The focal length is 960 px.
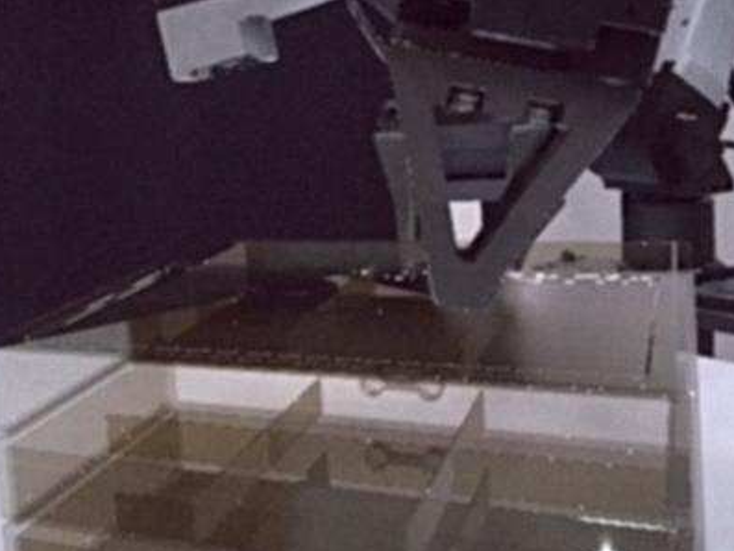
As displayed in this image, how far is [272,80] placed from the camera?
188.7 centimetres

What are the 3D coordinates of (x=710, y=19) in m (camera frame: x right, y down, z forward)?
(0.237, -0.180, 0.691)

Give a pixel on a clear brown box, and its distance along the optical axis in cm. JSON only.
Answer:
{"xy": [339, 450], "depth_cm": 29.6}

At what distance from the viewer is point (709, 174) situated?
0.69m

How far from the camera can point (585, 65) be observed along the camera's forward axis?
252 mm

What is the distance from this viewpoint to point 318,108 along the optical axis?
76.69 inches

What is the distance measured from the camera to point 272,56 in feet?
0.96

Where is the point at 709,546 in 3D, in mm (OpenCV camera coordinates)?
(128, 101, 399)

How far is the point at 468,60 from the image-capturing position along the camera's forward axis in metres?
0.26

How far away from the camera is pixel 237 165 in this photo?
6.145 ft

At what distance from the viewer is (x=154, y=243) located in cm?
177.1
